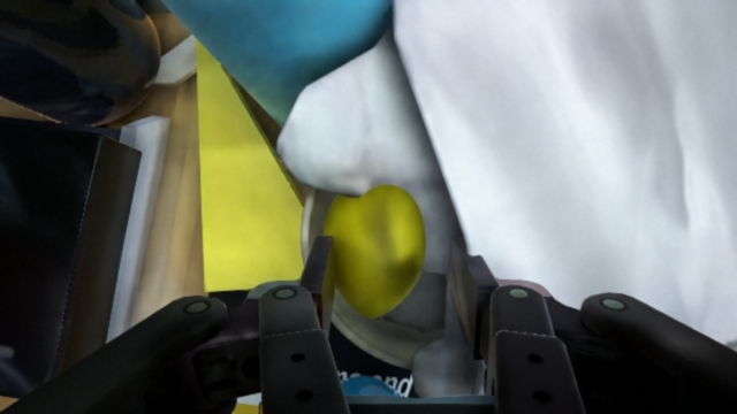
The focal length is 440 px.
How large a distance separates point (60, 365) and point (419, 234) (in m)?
0.188

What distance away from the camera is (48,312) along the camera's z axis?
20.9 centimetres

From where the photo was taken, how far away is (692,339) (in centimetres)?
8.2

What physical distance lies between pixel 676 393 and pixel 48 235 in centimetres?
25.2

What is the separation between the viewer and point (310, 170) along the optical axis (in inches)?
5.32

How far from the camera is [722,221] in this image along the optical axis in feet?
0.589

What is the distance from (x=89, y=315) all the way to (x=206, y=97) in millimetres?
130

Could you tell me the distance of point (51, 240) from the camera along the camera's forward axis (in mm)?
213

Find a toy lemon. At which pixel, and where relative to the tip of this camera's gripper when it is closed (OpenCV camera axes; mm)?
(386, 251), offset (-2, -5, -9)

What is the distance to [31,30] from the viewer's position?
184mm

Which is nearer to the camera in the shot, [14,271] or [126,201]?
[14,271]

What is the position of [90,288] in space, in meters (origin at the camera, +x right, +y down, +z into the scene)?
(-0.143, 0.042, 0.226)

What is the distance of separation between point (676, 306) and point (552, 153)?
88 mm

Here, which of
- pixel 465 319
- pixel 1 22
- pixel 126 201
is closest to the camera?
pixel 465 319

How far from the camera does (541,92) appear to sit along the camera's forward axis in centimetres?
14.8

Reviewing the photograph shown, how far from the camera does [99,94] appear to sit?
0.793ft

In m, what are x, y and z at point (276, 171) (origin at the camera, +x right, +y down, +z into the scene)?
(-0.049, -0.019, 0.237)
